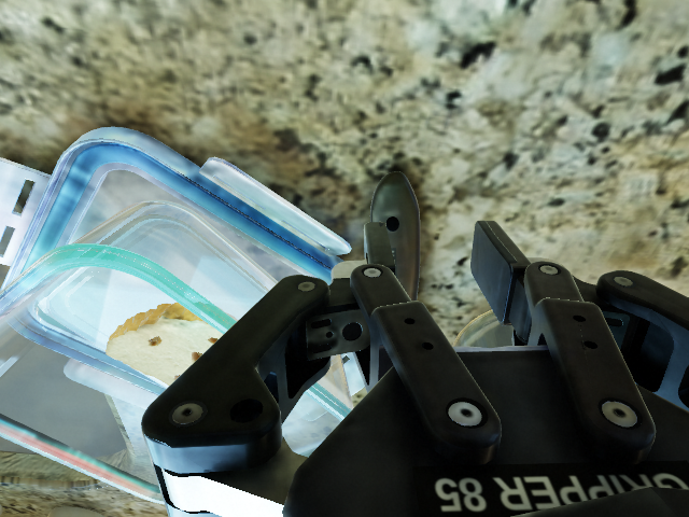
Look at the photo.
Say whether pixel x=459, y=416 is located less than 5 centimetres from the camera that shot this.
No
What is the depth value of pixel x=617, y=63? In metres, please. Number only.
0.173
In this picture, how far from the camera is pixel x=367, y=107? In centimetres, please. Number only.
19.0
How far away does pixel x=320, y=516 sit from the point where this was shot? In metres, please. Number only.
0.067
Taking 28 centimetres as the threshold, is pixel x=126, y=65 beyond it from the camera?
No
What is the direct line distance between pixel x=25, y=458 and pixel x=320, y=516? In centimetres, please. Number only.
52.7
